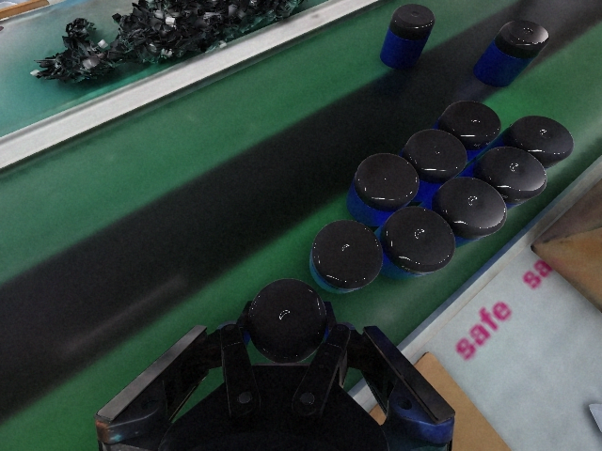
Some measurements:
Q1. Check whether the distance from the camera to the blue speaker at x=282, y=320 exceeds 8 centimeters.
A1. yes

Q2. how far away is point x=186, y=276 from the camera in this shot
A2. 21.8 centimeters

Q3. which one is more distant point x=88, y=187 or point x=362, y=432
A3. point x=88, y=187

Q4. I'd like the distance from the camera to point x=66, y=420.
A4. 17.6 centimeters

Q5. Figure out whether point x=328, y=240 or point x=367, y=65 is nearer the camera.
A5. point x=328, y=240

Q6. how far is the blue speaker at x=282, y=320 from point x=88, y=187 in real life
A6. 28.4 centimeters

Q7. Judging from the image, how far is point x=367, y=65 from point x=362, y=432?
A7. 42.2 centimeters

Q8. how far away is point x=501, y=233 from the camera in this shot
A8. 23.5 centimeters

